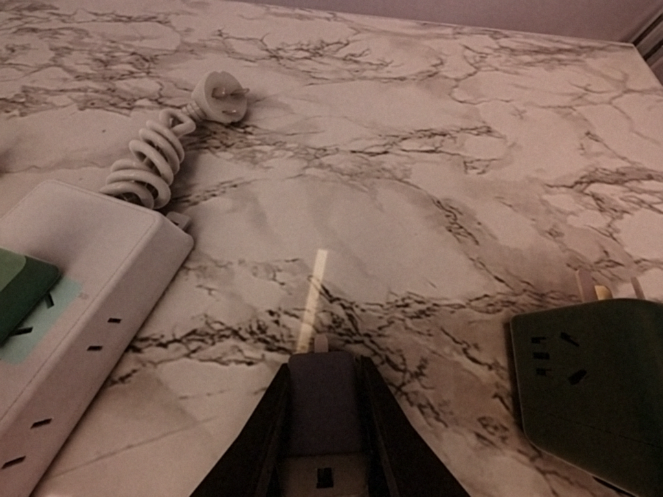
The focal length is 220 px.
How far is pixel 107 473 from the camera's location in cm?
9.7

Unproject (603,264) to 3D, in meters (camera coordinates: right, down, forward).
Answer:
(0.173, 0.010, 0.141)

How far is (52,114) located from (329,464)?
32.1 centimetres

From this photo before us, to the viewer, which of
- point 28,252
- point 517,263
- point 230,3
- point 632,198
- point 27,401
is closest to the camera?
point 27,401

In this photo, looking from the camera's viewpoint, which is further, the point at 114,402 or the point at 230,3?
the point at 230,3

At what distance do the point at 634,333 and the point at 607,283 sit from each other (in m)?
0.097

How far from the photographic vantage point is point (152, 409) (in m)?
0.106

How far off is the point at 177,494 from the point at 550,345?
171mm

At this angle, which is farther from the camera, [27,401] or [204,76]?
[204,76]

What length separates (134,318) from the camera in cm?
11.5

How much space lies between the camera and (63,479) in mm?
95

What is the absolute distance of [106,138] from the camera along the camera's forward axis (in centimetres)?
17.8

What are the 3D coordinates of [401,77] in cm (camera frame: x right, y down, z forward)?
(6.9, -16.8, 21.8)

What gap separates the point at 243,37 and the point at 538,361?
1.212 ft

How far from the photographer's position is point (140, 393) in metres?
0.109

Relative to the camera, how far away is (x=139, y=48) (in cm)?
23.1

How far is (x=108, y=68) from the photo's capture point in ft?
0.710
